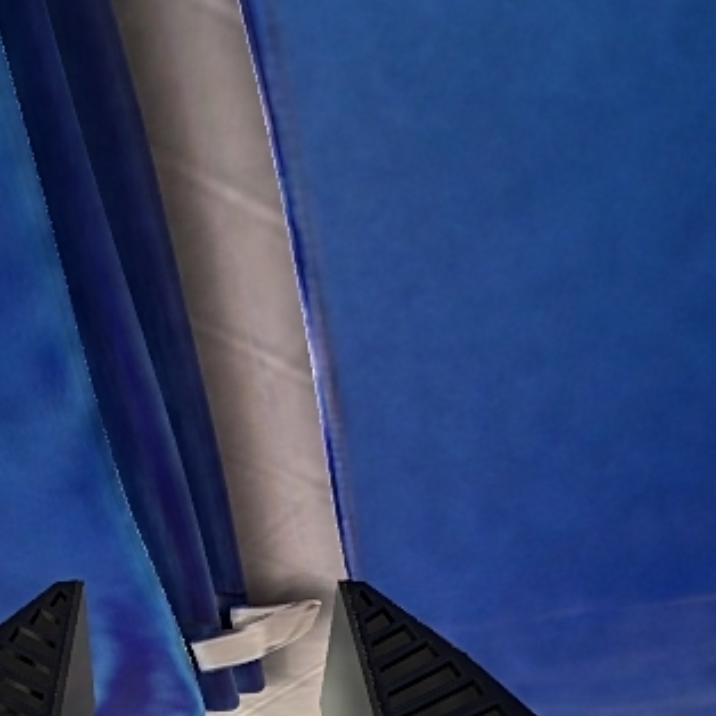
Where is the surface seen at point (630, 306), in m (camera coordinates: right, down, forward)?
(0.069, -0.015, 0.198)

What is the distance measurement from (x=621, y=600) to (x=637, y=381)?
0.370 ft

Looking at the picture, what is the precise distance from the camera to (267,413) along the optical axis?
21.8 centimetres

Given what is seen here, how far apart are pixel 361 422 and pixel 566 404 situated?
0.057m

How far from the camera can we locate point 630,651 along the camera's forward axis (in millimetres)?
321

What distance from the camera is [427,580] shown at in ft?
0.895

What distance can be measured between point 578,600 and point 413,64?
209 millimetres

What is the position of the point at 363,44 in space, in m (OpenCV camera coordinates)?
(0.003, -0.060, 0.148)

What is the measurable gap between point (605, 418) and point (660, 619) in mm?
126

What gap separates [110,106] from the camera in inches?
5.77

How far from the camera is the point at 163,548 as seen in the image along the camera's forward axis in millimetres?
230

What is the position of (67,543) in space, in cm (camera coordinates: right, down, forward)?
(-8.2, 5.2, 21.4)

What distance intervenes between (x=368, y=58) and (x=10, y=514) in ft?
0.491

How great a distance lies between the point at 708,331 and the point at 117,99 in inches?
6.11

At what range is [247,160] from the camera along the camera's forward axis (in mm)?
167

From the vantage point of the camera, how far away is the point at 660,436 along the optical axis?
23.2 cm

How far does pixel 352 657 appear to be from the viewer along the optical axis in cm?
10.9

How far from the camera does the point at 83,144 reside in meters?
0.147
